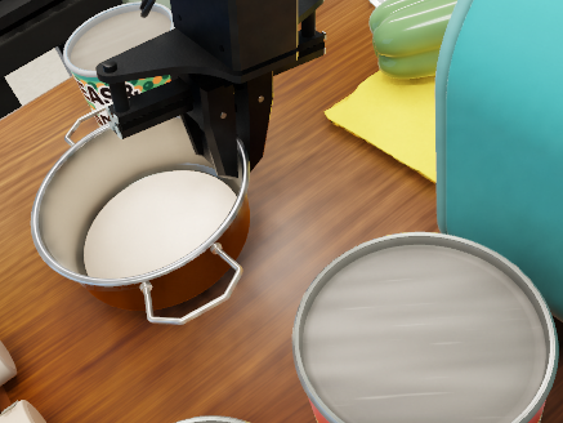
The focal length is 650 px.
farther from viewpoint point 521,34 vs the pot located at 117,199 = pot located at 117,199
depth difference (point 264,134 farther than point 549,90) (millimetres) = 122
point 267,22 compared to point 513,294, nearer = point 513,294
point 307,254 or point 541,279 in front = point 541,279
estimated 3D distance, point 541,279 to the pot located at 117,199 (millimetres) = 202
